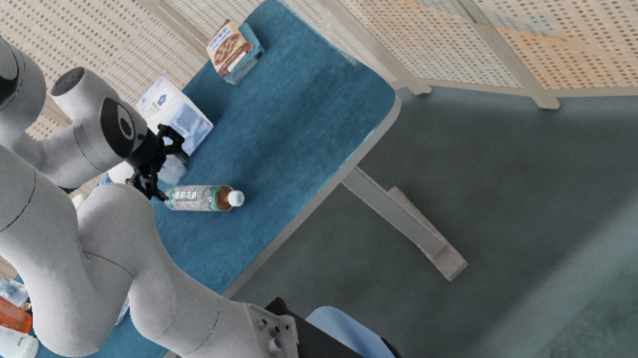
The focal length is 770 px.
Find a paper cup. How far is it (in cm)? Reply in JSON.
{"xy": [20, 342], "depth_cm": 176.9}
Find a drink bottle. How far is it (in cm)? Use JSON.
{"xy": [207, 200], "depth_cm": 154.2}
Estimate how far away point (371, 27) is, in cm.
228.6
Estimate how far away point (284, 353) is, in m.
1.214
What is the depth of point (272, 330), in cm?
121.7
